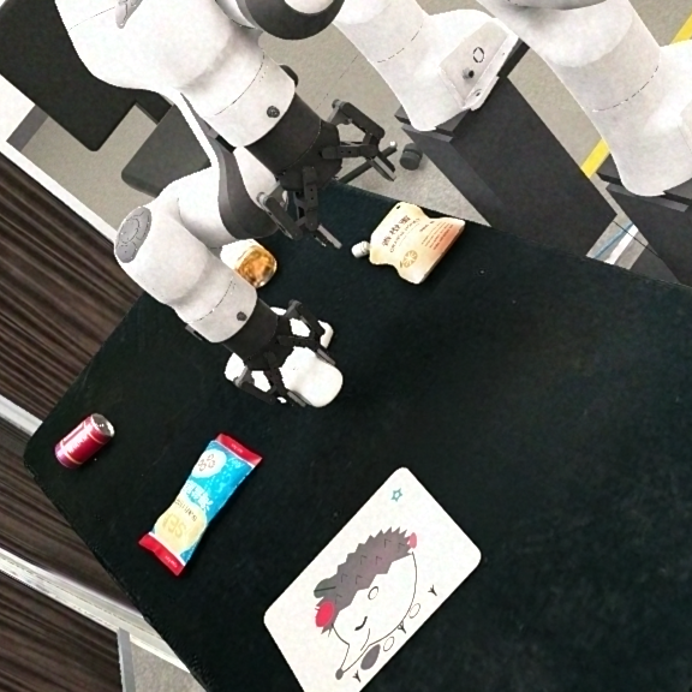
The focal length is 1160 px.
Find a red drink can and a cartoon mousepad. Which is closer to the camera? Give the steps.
Red drink can: pixel (73, 446), depth ≈ 190.6 cm
Cartoon mousepad: pixel (352, 584), depth ≈ 137.8 cm
Comparison: 137.8 < 190.6
Answer: cartoon mousepad
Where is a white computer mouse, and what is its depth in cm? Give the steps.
Position in the image: (308, 381)
Edge pixels: (301, 398), (328, 362)
Size in the image = √((328 - 301)² + (398 - 362)²) = 45 px
Physical size ≈ 5.9 cm
Distance from the camera = focal length × physical size / size in the image = 1160 × 5.9 / 45 = 152.1 cm
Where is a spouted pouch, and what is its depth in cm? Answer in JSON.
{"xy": [422, 252], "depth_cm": 162.3}
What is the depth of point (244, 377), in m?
1.497
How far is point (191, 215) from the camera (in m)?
1.398
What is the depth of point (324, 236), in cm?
122.2
